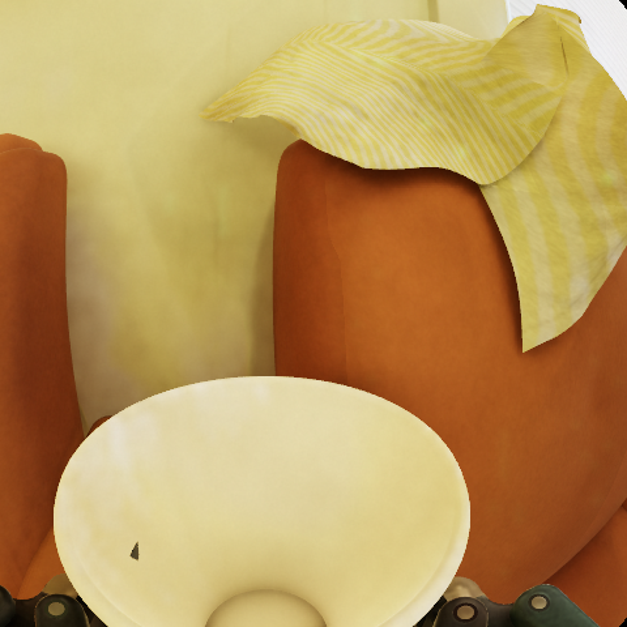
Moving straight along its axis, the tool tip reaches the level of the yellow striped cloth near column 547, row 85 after 0.7cm.
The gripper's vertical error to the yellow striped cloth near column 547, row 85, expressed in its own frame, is 20.4cm up.
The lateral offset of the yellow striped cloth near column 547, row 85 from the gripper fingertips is 15.7cm right.
